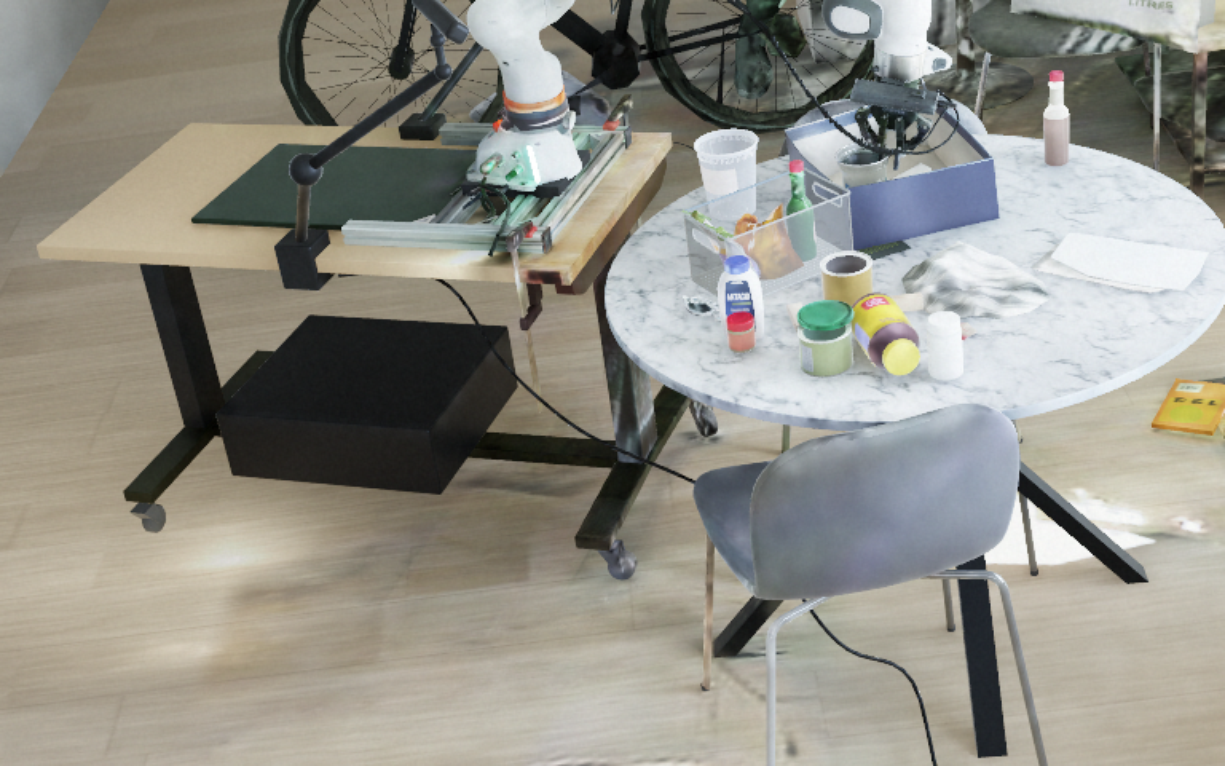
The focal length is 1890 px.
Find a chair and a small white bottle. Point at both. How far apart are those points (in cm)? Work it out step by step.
Chair: pixel (868, 527), depth ~ 277.2 cm
Small white bottle: pixel (938, 359), depth ~ 284.1 cm
Gap in the image plane ~ 27.1 cm
Depth gap = 284.1 - 277.2 = 6.9 cm
Straight-line distance = sqrt(gap in the image plane**2 + depth gap**2) = sqrt(27.1**2 + 6.9**2) = 28.0 cm
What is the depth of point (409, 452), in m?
3.88
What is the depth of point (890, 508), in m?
2.75
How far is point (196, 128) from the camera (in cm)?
426.1
